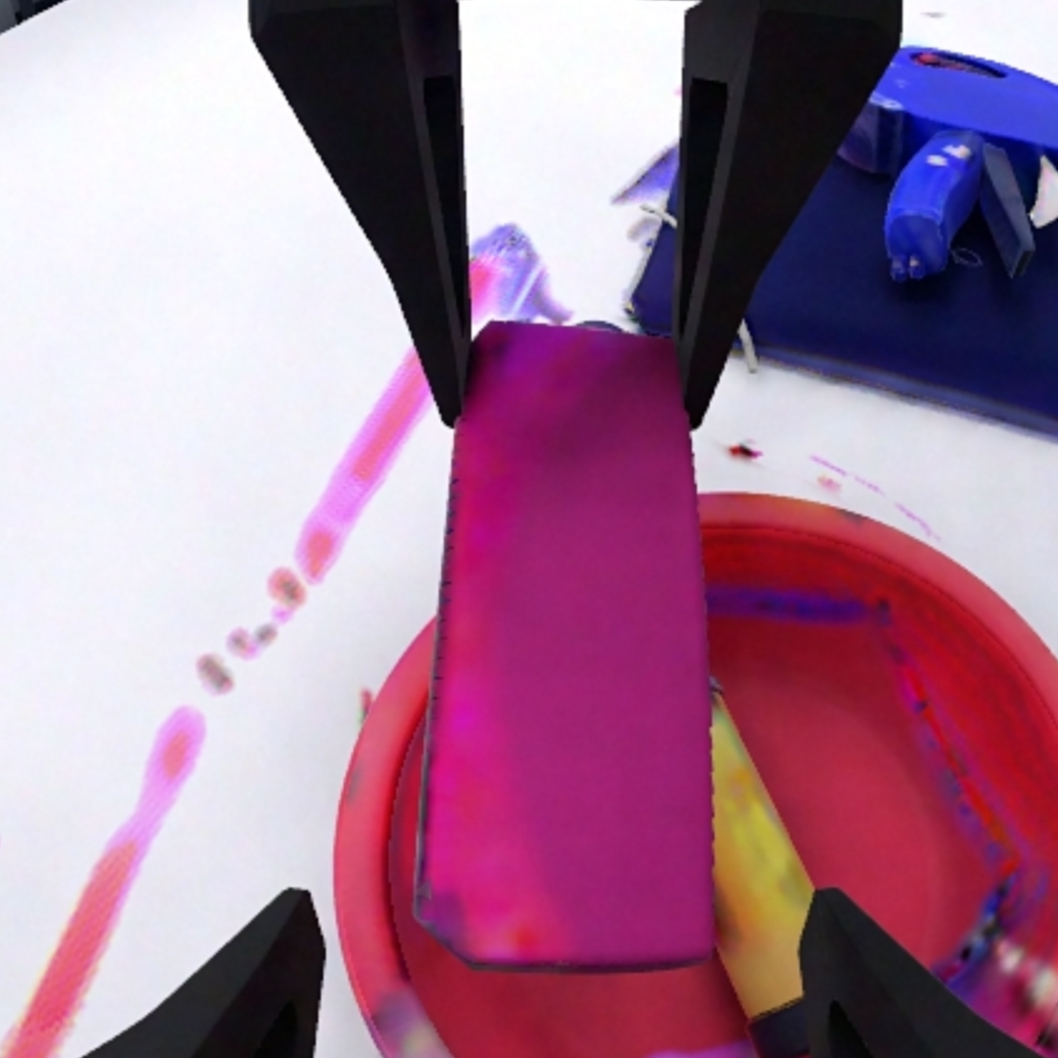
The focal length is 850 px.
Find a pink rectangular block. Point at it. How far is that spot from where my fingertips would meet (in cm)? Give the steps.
Where the fingertips would meet: pixel (562, 928), depth ~ 9.7 cm
Pink rectangular block: pixel (517, 798), depth ~ 9.7 cm
Ahead = object depth - fingertip depth = 9.7 - 9.7 = 0.0 cm
Right of the fingertips ~ -0.5 cm
Down from the fingertips ~ -1.9 cm
Straight-line distance = sqrt(ahead**2 + right**2 + down**2) = sqrt(0.0**2 + (-0.5)**2 + (-1.9)**2) = 2.0 cm
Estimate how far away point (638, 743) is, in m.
0.102
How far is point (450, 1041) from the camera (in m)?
0.138
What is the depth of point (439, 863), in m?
0.092
